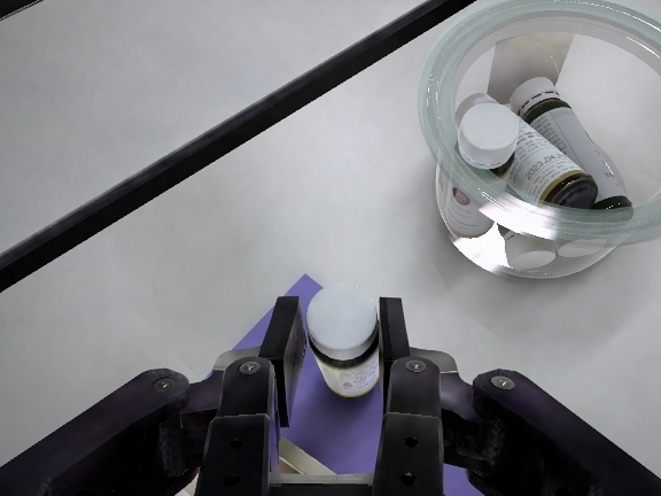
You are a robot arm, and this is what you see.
Question: Verify: pixel 193,281 has smaller depth from the camera than pixel 573,469.
[A] Yes
[B] No
Answer: [B]

Question: Quick check: how far is pixel 139,137 from pixel 465,141?
[A] 29cm
[B] 19cm
Answer: [B]

Question: Distance from camera: which is greater, pixel 465,141 or pixel 139,137?
[A] pixel 465,141
[B] pixel 139,137
Answer: [B]

Question: I want the depth gap: how far behind pixel 56,80 is pixel 4,273?
[A] 4cm
[B] 27cm
[C] 14cm
[D] 7cm
Answer: [D]

